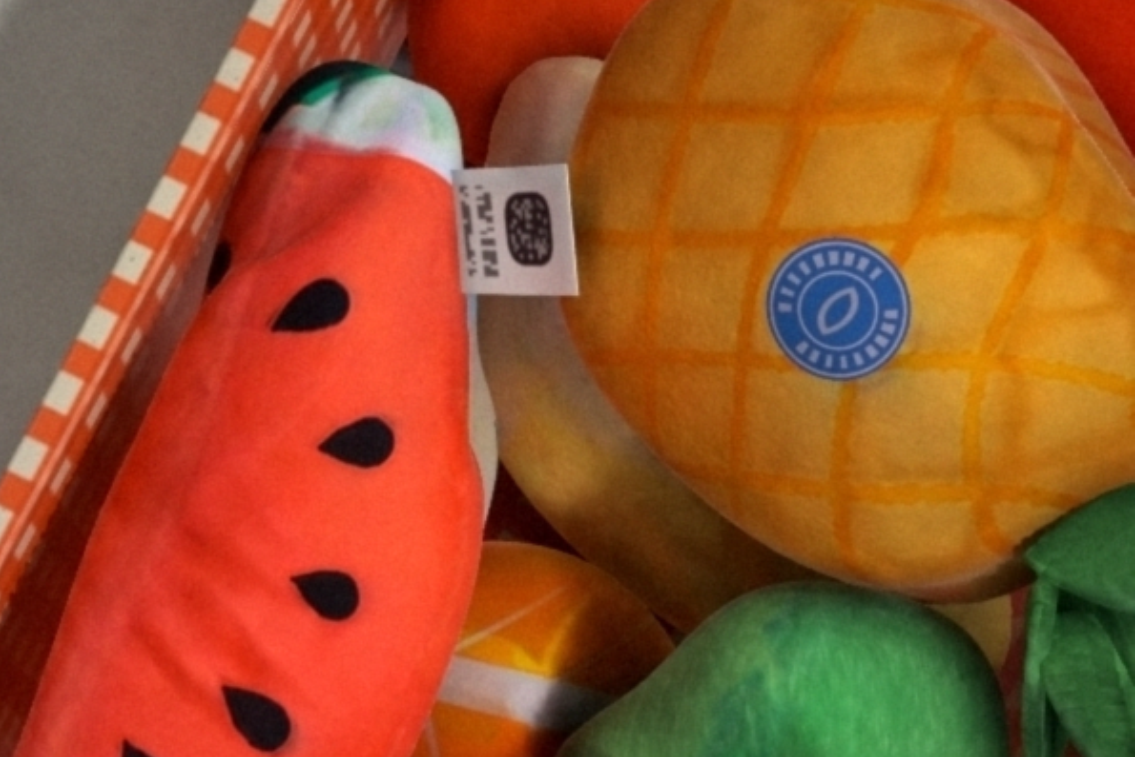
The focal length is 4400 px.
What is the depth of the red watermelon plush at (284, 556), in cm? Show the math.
True span ~ 5.4 cm
Opposite edges: (110, 487), (461, 627)
Apparent span = sqrt((461 - 110)**2 + (627 - 487)**2) = 378 px
Distance = focal length * true span / apparent span = 4400 * 5.4 / 378 = 62.9 cm
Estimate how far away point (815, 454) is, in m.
0.606
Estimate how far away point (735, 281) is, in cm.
60.2
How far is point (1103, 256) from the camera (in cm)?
59.8
